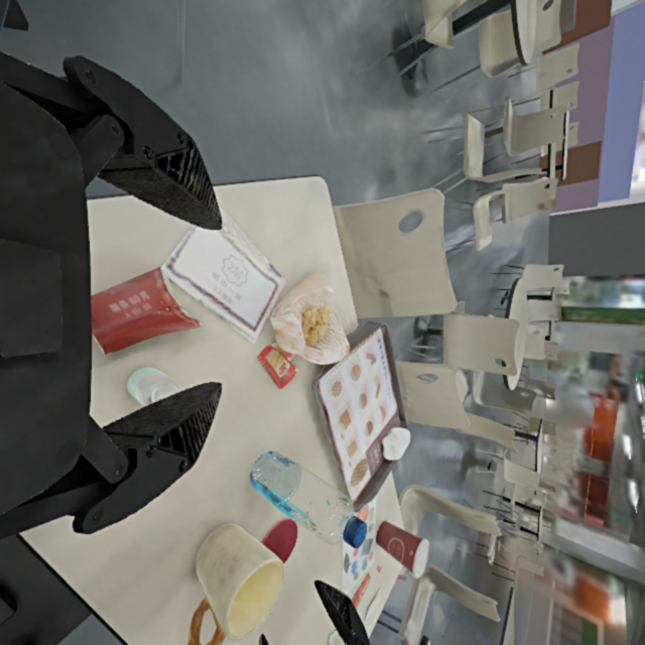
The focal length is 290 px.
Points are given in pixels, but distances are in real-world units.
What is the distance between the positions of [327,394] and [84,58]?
0.584 m

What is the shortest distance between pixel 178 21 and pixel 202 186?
3.618 feet

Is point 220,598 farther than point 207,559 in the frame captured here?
No

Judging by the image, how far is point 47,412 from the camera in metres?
0.061

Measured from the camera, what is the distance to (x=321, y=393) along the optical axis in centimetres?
60.2

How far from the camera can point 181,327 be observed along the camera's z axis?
0.361 metres

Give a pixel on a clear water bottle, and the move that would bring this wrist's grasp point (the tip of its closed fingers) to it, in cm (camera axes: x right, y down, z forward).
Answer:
(308, 491), offset (4.5, 24.6, 20.6)

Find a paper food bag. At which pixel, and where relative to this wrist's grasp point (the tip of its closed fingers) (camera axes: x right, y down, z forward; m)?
(308, 290), offset (0.040, -0.045, 0.305)

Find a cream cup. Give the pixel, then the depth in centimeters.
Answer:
(230, 592), 36.1 centimeters

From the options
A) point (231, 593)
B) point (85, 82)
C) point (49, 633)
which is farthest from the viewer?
point (49, 633)

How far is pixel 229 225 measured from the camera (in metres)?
0.430

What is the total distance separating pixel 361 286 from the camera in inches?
37.53

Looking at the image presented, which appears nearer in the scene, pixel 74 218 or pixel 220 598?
pixel 74 218

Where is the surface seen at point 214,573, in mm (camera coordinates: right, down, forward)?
(-145, 337, 389)

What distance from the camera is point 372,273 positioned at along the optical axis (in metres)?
0.902

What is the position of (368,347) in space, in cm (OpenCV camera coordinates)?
(11.3, 6.1, 71.4)

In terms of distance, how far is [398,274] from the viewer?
0.853 m

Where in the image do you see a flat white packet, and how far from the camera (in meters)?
[248, 291], 0.460 meters

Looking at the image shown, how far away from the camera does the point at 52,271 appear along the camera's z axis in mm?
59

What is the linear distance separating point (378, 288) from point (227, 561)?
2.440 feet

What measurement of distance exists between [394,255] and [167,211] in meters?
0.750
